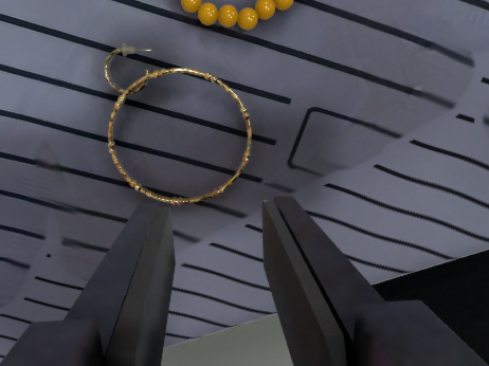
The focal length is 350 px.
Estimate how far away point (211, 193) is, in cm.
16.4
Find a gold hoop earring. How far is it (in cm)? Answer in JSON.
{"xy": [112, 84], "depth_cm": 14.2}
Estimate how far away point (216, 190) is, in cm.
16.2
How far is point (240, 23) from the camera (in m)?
0.131
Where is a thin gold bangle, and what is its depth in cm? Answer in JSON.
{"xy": [119, 104], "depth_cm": 14.1}
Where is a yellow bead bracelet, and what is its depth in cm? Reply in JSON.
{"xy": [266, 5], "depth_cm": 12.8}
